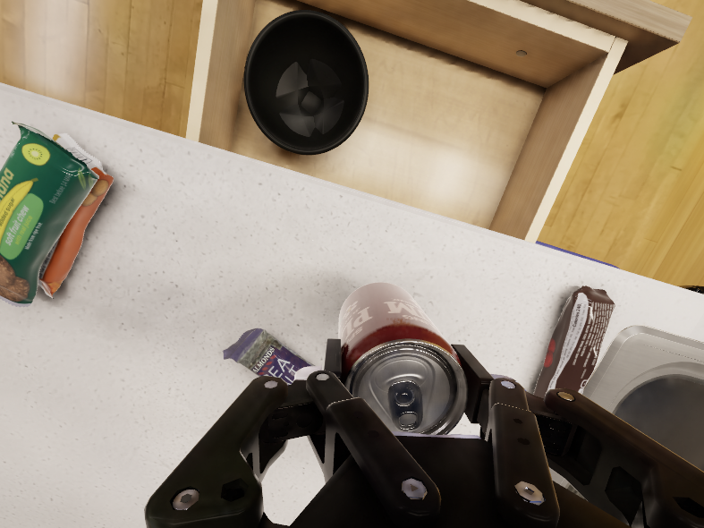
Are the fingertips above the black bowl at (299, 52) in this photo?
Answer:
No.
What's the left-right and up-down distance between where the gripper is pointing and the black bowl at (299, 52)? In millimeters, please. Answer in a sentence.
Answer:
The end effector points straight at the black bowl at (299, 52) after shifting 71 mm to the left and 231 mm up.
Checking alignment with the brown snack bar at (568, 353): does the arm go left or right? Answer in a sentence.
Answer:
To line up with the brown snack bar at (568, 353), the gripper must shift right.
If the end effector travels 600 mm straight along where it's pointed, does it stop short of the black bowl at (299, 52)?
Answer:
no
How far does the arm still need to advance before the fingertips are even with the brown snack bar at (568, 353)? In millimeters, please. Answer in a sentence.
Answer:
For the fingertips to be even with the brown snack bar at (568, 353), the arm must advance 94 mm.
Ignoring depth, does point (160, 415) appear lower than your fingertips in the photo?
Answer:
Yes.
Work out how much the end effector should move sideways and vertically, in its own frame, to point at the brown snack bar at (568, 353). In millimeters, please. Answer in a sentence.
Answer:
The alignment correction needed for the brown snack bar at (568, 353) in the gripper's own frame is 169 mm to the right and 45 mm down.
